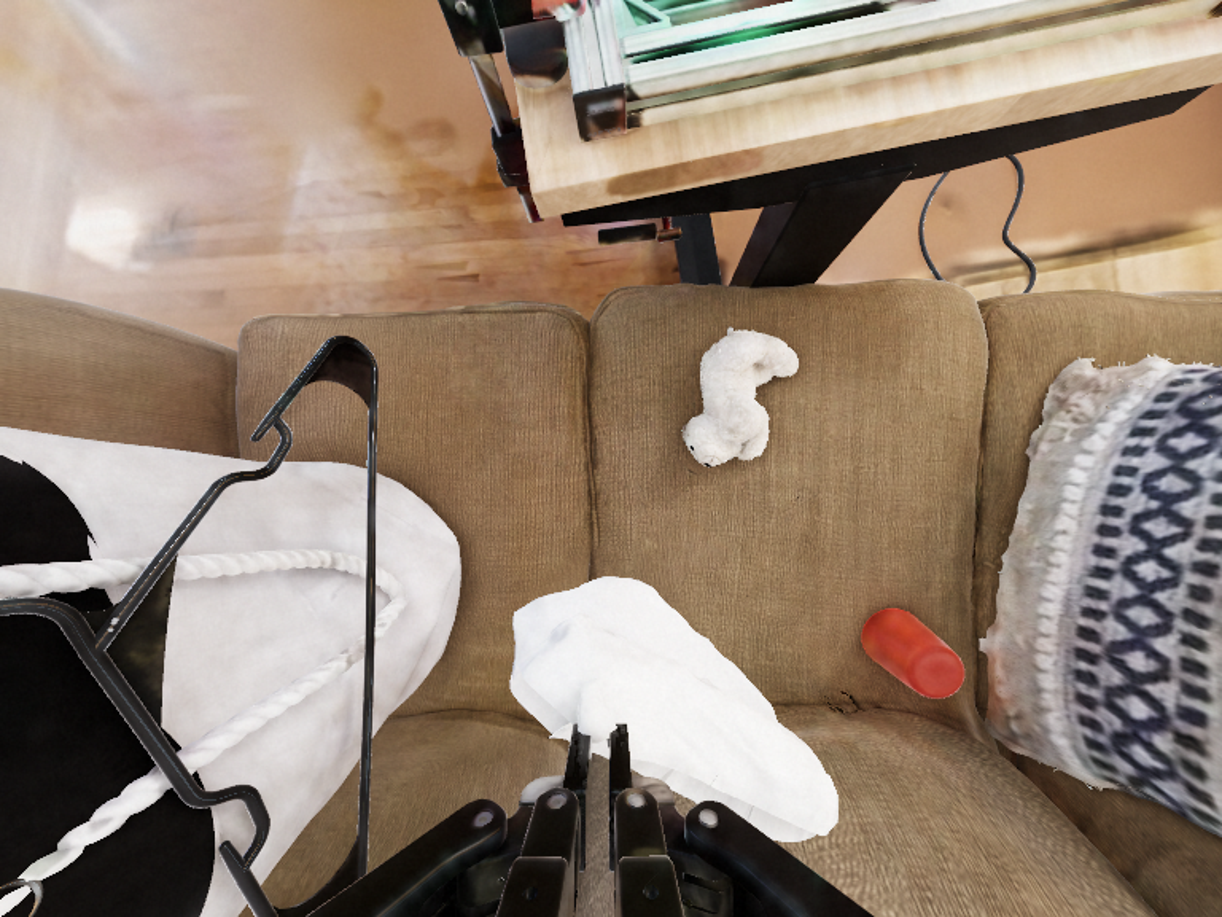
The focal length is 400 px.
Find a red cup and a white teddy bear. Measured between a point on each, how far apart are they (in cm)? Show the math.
Red cup: at (914, 651), depth ≈ 44.6 cm
White teddy bear: at (732, 357), depth ≈ 46.2 cm
Gap in the image plane ≈ 39.0 cm
Depth gap = 46.2 - 44.6 = 1.6 cm
Total distance = √(gap in the image plane² + depth gap²) = √(39.0² + 1.6²) = 39.0 cm
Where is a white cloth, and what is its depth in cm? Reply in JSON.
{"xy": [597, 685], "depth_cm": 15.5}
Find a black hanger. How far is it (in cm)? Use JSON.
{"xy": [116, 663], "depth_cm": 18.5}
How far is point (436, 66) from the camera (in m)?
1.16
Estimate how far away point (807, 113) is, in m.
0.31
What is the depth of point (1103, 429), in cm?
43.5
